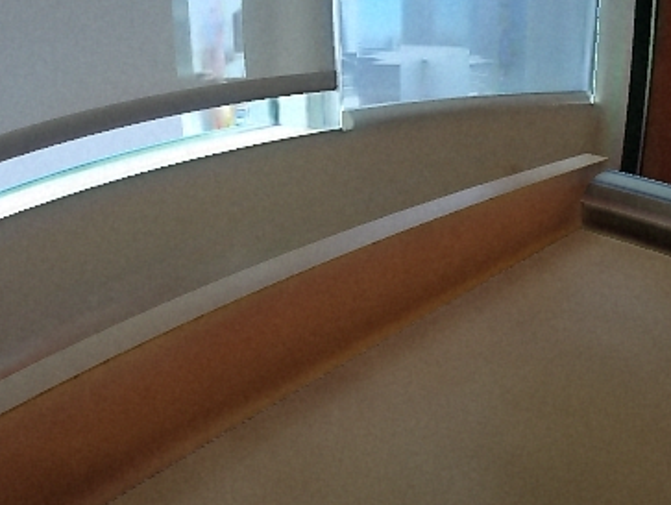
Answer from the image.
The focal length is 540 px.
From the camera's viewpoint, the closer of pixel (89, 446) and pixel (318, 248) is pixel (89, 446).
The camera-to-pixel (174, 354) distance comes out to 9.6 inches.
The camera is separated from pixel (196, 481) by 9.2 inches.
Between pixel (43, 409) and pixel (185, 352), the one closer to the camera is pixel (43, 409).
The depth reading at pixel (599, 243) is 19.2 inches.
